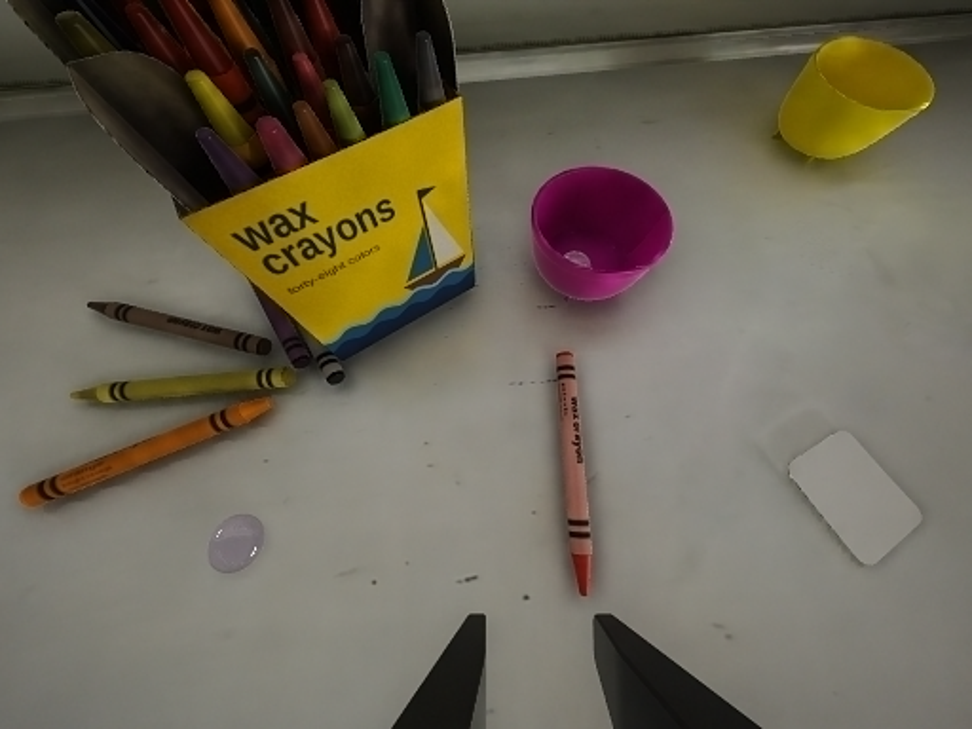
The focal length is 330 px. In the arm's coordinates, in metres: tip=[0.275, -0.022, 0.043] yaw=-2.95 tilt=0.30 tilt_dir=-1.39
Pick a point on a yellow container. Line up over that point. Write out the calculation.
Yellow container: pixel (859, 99)
Going straight down, the gripper lands at: (519, 580)
Offset right in the picture ≈ 0.208 m
Offset up in the picture ≈ 0.246 m
Picture right, in the arm's axes = (cos(yaw), sin(yaw)) = (cos(-2.95), sin(-2.95)) = (-0.982, -0.190)
Picture up, in the arm's axes = (-sin(yaw), cos(yaw)) = (0.190, -0.982)
Move = offset right · picture right + offset up · picture up = 0.208 · (-0.982, -0.190) + 0.246 · (0.190, -0.982) = (-0.158, -0.281) m
New position = tip + move = (0.275, -0.022) + (-0.158, -0.281) = (0.117, -0.303) m
Distance to move = √((-0.158)² + (-0.281)²) = 0.322 m
Lined up already (within 0.02 m)? 0.322 ≥ 0.02, so no
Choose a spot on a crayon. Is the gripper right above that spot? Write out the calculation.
Crayon: pixel (568, 437)
Going straight down, the gripper lands at: (519, 580)
Offset right in the picture ≈ 0.021 m
Offset up in the picture ≈ 0.051 m
Picture right, in the arm's axes = (cos(yaw), sin(yaw)) = (cos(-2.95), sin(-2.95)) = (-0.982, -0.190)
Picture up, in the arm's axes = (-sin(yaw), cos(yaw)) = (0.190, -0.982)
Move = offset right · picture right + offset up · picture up = 0.021 · (-0.982, -0.190) + 0.051 · (0.190, -0.982) = (-0.011, -0.054) m
New position = tip + move = (0.275, -0.022) + (-0.011, -0.054) = (0.264, -0.076) m
Distance to move = √((-0.011)² + (-0.054)²) = 0.055 m
Lined up (within 0.02 m)? 0.055 ≥ 0.02, so no
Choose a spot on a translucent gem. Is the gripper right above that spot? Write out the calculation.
Translucent gem: pixel (234, 540)
Going straight down, the gripper lands at: (519, 580)
Offset right in the picture ≈ -0.102 m
Offset up in the picture ≈ 0.015 m
Picture right, in the arm's axes = (cos(yaw), sin(yaw)) = (cos(-2.95), sin(-2.95)) = (-0.982, -0.190)
Picture up, in the arm's axes = (-sin(yaw), cos(yaw)) = (0.190, -0.982)
Move = offset right · picture right + offset up · picture up = -0.102 · (-0.982, -0.190) + 0.015 · (0.190, -0.982) = (0.103, 0.005) m
New position = tip + move = (0.275, -0.022) + (0.103, 0.005) = (0.378, -0.017) m
Distance to move = √(0.103² + 0.005²) = 0.103 m
Lined up (within 0.02 m)? 0.103 ≥ 0.02, so no
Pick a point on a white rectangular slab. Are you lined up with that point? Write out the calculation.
White rectangular slab: pixel (866, 524)
Going straight down, the gripper lands at: (519, 580)
Offset right in the picture ≈ 0.133 m
Offset up in the picture ≈ 0.019 m
Picture right, in the arm's axes = (cos(yaw), sin(yaw)) = (cos(-2.95), sin(-2.95)) = (-0.982, -0.190)
Picture up, in the arm's axes = (-sin(yaw), cos(yaw)) = (0.190, -0.982)
Move = offset right · picture right + offset up · picture up = 0.133 · (-0.982, -0.190) + 0.019 · (0.190, -0.982) = (-0.127, -0.044) m
New position = tip + move = (0.275, -0.022) + (-0.127, -0.044) = (0.148, -0.066) m
Distance to move = √((-0.127)² + (-0.044)²) = 0.134 m
Lined up (within 0.02 m)? 0.134 ≥ 0.02, so no
